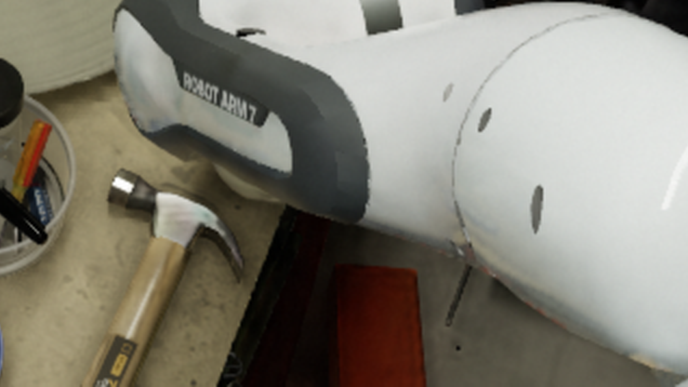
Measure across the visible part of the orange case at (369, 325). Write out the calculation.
Actual span ≈ 11.4 cm
Edge pixels: (326, 325), (421, 325)
Span in the image = 421 − 326 = 95 px
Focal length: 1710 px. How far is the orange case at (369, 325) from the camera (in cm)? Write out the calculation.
Distance from the camera = focal length × actual span / span in the image = 1710 × 11.4 / 95 = 205.2 cm
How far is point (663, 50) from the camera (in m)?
0.561
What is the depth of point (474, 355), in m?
2.058
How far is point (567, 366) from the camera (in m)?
2.057
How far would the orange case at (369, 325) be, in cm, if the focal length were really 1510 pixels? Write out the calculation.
Distance from the camera = focal length × actual span / span in the image = 1510 × 11.4 / 95 = 181.2 cm
